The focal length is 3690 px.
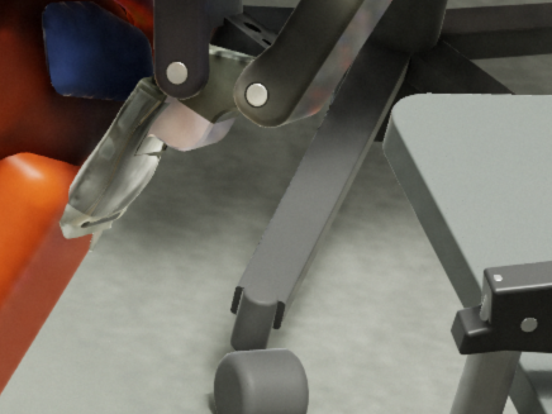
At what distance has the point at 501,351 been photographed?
1.241m

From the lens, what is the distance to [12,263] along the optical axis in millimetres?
819

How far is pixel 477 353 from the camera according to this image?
48.80 inches

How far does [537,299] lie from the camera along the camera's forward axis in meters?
1.225

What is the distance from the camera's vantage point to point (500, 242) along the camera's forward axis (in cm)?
132.1

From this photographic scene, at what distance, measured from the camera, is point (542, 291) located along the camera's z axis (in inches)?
48.18

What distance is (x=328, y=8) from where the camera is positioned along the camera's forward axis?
0.795 meters

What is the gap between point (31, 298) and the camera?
2.764 feet

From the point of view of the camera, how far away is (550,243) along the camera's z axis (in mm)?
1327
